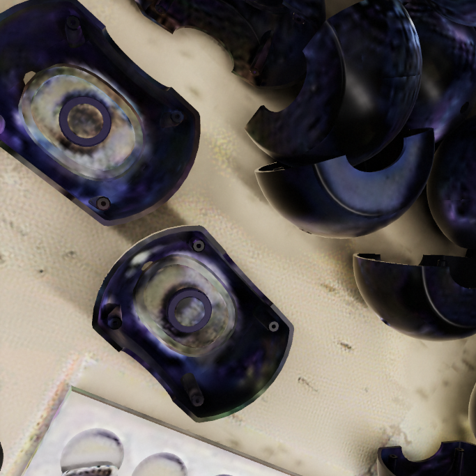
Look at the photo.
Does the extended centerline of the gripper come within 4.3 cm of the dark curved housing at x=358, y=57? nope
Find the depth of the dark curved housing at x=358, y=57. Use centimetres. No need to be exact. approximately 19 cm
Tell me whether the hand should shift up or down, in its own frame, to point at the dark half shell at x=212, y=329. down
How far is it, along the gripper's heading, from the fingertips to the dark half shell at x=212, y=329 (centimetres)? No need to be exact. approximately 13 cm
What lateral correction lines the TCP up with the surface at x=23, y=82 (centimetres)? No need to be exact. 10 cm to the left
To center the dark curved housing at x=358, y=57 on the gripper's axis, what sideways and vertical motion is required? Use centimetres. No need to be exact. 4 cm to the right / 5 cm up
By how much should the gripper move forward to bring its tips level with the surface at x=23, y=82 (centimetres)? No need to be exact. approximately 15 cm
